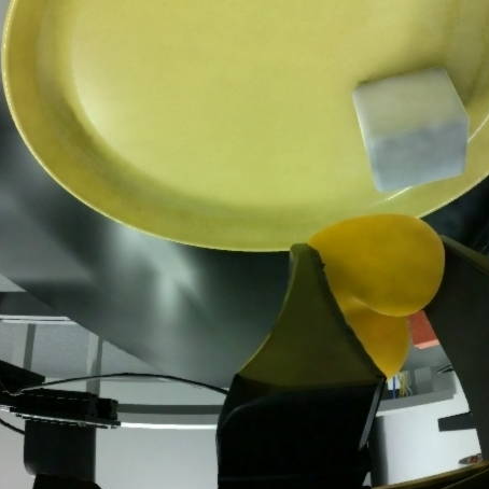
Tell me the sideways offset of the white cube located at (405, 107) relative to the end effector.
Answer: 0.015 meters to the right
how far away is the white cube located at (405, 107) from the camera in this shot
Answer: 0.126 meters
